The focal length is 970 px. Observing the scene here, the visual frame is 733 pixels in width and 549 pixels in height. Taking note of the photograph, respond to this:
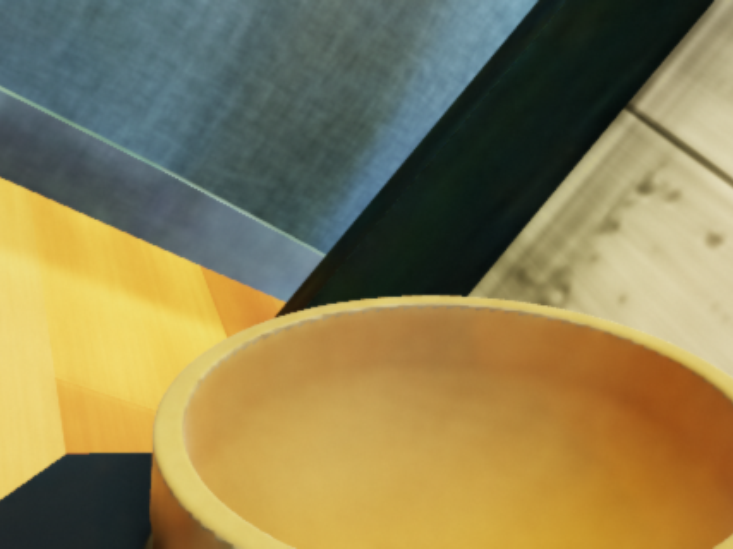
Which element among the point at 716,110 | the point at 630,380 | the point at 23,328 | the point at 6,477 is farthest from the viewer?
the point at 716,110

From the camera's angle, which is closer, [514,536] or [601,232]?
[514,536]

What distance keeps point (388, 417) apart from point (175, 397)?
0.03 metres

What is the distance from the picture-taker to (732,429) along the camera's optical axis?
0.07m

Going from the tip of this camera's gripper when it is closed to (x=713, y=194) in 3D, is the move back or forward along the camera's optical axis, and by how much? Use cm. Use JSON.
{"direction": "forward", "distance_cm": 14.4}

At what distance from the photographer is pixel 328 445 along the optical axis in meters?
0.09

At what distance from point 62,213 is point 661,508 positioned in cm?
23.4

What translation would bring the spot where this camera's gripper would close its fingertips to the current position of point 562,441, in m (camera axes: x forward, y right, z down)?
(0.000, 0.011, -0.007)

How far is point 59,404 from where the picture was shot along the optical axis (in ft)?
0.68

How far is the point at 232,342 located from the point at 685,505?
0.04 metres

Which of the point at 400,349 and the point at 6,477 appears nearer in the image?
the point at 400,349

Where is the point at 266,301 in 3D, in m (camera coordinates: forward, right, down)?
(0.326, -0.034, 0.009)

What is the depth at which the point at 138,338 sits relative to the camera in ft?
0.82

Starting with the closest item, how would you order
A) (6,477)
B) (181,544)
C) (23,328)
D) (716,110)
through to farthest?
(181,544) → (6,477) → (23,328) → (716,110)

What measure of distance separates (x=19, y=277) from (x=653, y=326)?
0.508 ft

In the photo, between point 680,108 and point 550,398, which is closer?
point 550,398

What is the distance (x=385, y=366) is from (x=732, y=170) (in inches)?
6.59

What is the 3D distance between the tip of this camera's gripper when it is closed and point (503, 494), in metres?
0.006

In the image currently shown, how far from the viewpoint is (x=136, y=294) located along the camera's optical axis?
27.0 cm

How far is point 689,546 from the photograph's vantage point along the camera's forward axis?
0.249 feet

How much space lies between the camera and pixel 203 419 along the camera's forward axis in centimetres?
7.6

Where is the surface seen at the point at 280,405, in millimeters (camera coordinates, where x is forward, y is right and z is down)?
(86, -8, 12)

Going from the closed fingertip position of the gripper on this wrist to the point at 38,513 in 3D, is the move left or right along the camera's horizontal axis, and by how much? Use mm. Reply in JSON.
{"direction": "left", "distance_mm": 30}

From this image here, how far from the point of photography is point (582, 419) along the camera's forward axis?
8.9 centimetres

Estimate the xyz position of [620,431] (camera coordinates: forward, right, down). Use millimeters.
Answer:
(86, 22, 14)

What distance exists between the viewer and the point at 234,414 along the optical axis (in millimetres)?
81
